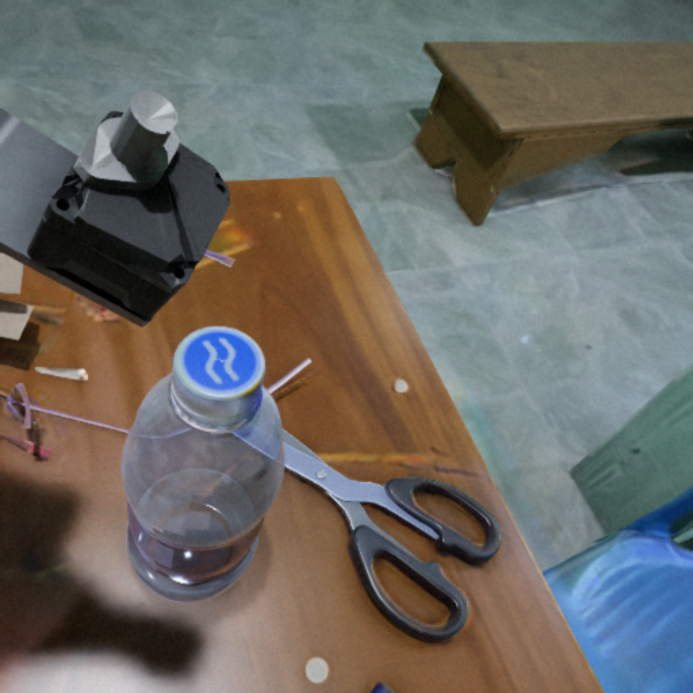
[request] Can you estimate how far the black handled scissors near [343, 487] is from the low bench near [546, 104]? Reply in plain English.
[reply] A straight line from the low bench near [546, 104] to the black handled scissors near [343, 487] would be 1595 millimetres long.
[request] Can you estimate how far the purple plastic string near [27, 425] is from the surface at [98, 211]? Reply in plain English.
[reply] A straight line from the surface at [98, 211] to the purple plastic string near [27, 425] would be 255 millimetres long.
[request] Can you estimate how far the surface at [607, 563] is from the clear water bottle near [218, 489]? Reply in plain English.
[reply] A straight line from the clear water bottle near [218, 489] to the surface at [607, 563] would be 725 millimetres long.
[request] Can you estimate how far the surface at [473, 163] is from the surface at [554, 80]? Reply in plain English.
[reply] A straight line from the surface at [554, 80] to the surface at [473, 163] would be 314 millimetres long.
